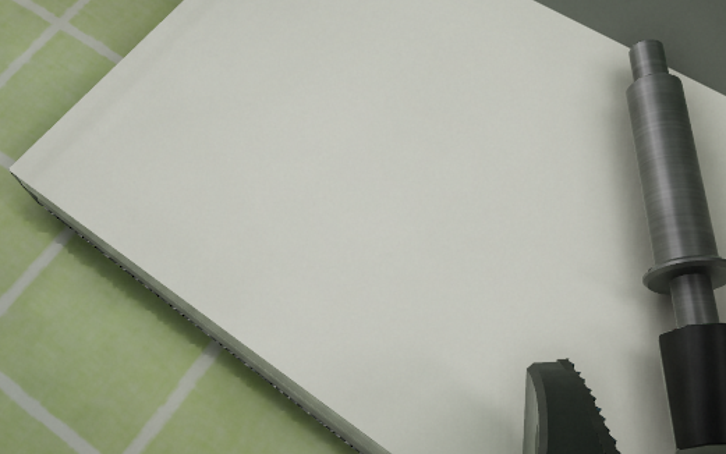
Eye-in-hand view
distance from the spindle @ 701,419 to the point at 684,63? Answer: around 0.084 m
Out of the point at 432,194 and the spindle @ 701,419, which one is the farther away? Answer: the point at 432,194
Guess how far the point at 155,393 is from the lens. Answer: around 0.156 m
Please report the distance between the lens and the point at 627,431. Answer: around 0.132 m
In three-dimensional space, how far apart are the point at 432,194 and the point at 485,312? Answer: around 0.028 m
Distance of the point at 432,314 from the lens? Answer: around 0.143 m
